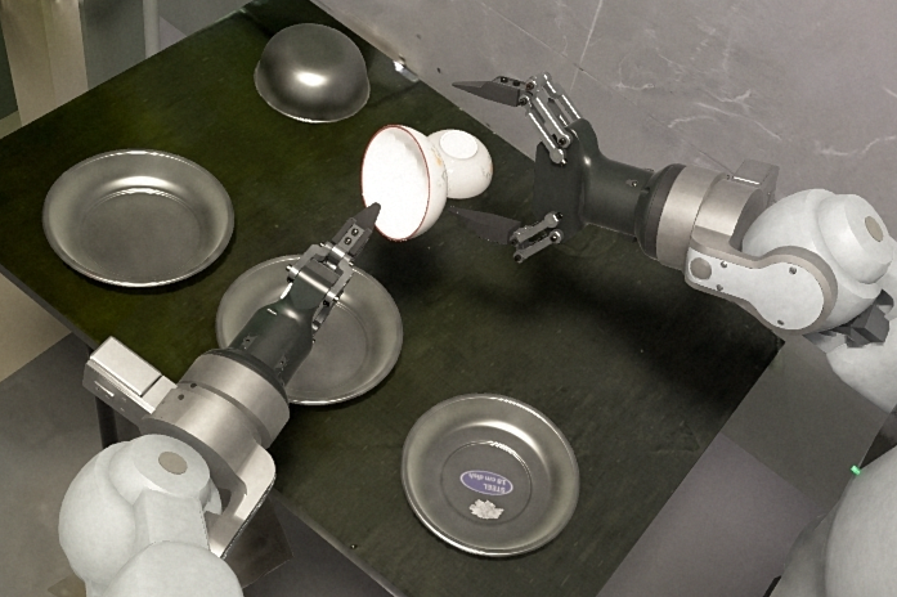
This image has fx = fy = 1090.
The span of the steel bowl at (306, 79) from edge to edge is 12.0 centimetres.
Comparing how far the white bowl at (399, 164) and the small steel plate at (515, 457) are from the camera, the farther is the small steel plate.
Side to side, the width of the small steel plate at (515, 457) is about 16.2 centimetres.
